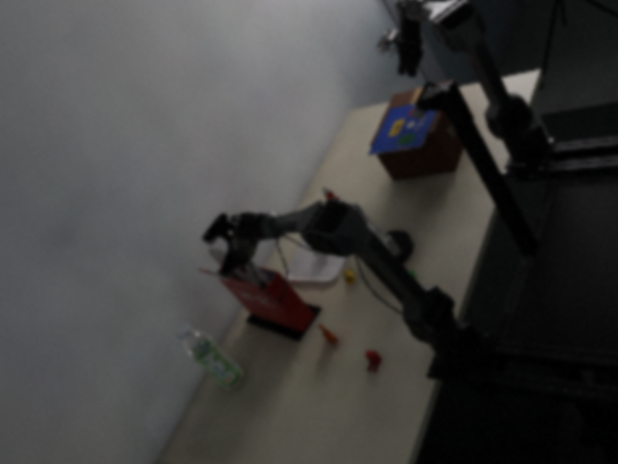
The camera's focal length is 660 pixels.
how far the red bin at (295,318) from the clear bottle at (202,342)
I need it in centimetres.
about 25 centimeters

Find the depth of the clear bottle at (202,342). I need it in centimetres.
about 166 centimeters

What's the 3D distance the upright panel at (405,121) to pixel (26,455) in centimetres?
about 130 centimeters

